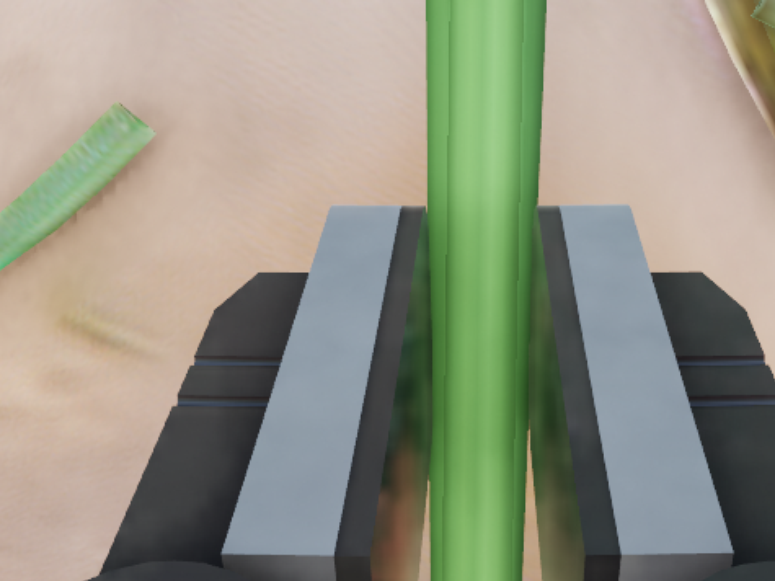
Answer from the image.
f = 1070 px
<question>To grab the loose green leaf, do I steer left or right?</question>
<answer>left</answer>
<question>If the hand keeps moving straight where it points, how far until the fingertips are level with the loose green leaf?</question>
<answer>80 mm</answer>
